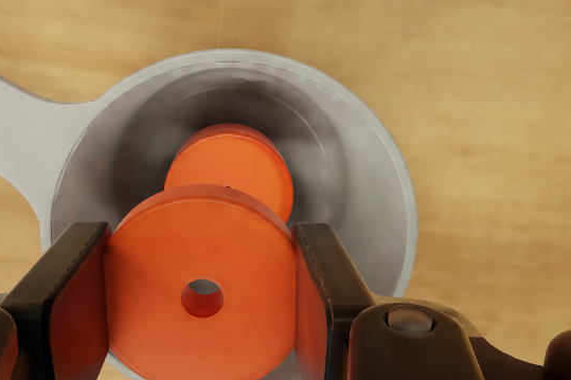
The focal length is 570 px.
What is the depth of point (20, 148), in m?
0.124
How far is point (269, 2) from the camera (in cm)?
17.1
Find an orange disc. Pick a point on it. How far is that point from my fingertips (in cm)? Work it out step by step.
Where the fingertips would meet: pixel (203, 271), depth ≈ 10.7 cm
Orange disc: pixel (241, 253), depth ≈ 9.6 cm
Forward = object depth − fingertip depth = 9.6 − 10.7 = -1.1 cm
Right of the fingertips ≈ 0.7 cm
Down from the fingertips ≈ -0.4 cm
Distance = √(forward² + right² + down²) = √((-1.1)² + 0.7² + (-0.4)²) = 1.4 cm
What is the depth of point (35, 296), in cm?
7.1
